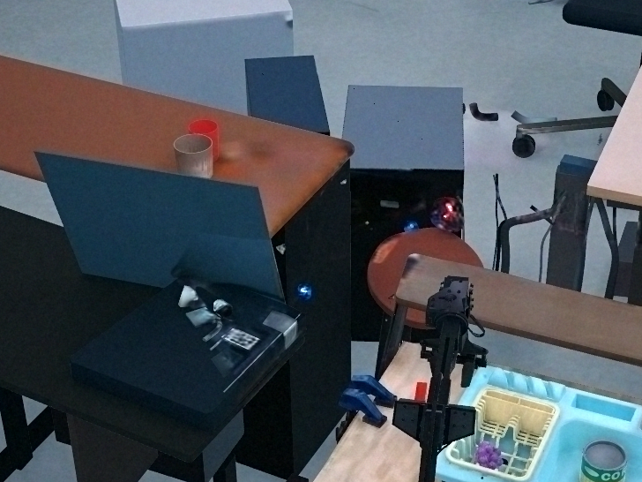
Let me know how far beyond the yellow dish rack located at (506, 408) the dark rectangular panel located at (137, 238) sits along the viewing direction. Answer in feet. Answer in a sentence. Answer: With the yellow dish rack located at (506, 408) set to zero depth, the dark rectangular panel located at (137, 238) sits at 1.5 feet.
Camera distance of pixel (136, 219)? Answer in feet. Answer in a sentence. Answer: The distance between the camera and pixel (136, 219) comes out to 8.2 feet.
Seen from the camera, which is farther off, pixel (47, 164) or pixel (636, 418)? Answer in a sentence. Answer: Out of pixel (47, 164) and pixel (636, 418), the one further from the camera is pixel (47, 164).
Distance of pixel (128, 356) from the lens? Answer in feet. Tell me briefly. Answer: Along the camera's viewing axis, pixel (128, 356) is 7.9 feet out.
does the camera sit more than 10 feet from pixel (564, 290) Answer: no
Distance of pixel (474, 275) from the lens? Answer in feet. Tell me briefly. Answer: Pixel (474, 275) sits 7.7 feet from the camera.
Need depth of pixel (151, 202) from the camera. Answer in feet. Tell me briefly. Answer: From the lens, pixel (151, 202) is about 8.1 feet away.
